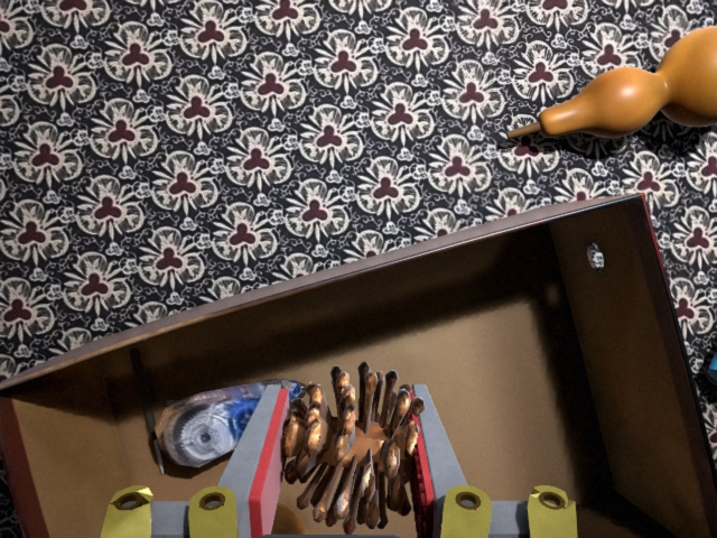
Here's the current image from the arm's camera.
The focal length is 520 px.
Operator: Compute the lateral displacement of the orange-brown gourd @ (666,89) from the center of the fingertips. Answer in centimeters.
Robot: right by 18.9 centimeters
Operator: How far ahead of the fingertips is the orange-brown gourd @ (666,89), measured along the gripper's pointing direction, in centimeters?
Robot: ~16.6 centimeters
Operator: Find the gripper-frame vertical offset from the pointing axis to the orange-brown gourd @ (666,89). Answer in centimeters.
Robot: up by 11.9 centimeters
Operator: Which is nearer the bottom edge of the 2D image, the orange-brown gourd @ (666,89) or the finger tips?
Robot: the finger tips
